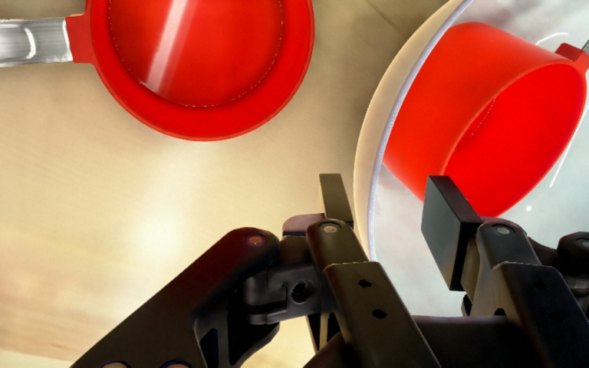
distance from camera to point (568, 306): 0.091 metres.
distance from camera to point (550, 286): 0.097 metres.
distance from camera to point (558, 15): 0.233 metres.
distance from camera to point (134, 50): 0.189 metres.
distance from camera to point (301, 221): 0.139 metres.
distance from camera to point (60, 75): 0.184 metres.
